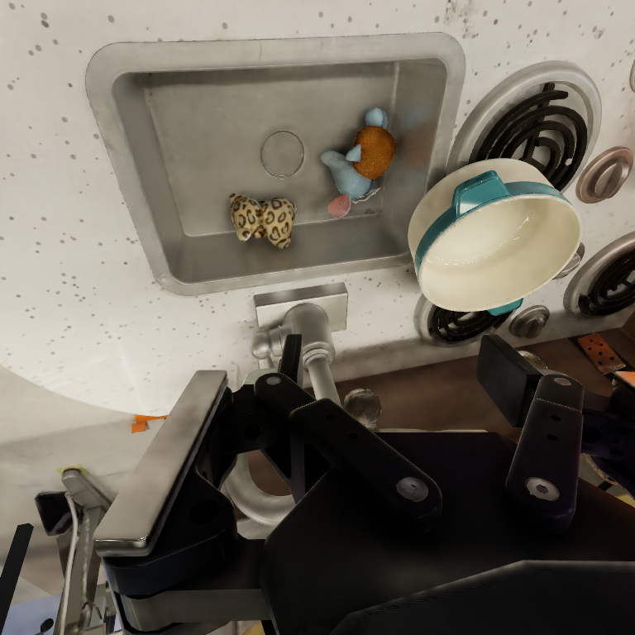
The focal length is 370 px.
Prompt: what is distance of the hob knob at [603, 185] to the camera
Response: 13.8 inches.

Prompt: Which one is more in the foreground, the stove knob at [529, 331] or the tap lever at [261, 348]?
Response: The tap lever.

Prompt: What's the as-the-crow-flies distance from the white pot at [496, 231] to the spotted beige plush toy at [245, 209]?
Response: 9.2 inches.

Prompt: What distance separates the hob knob at [603, 185] from the tap lever at [261, 348]?
Response: 14.0 inches.

Prompt: Give me the depth of the spotted beige plush toy at [245, 209].
Response: 13.5 inches.

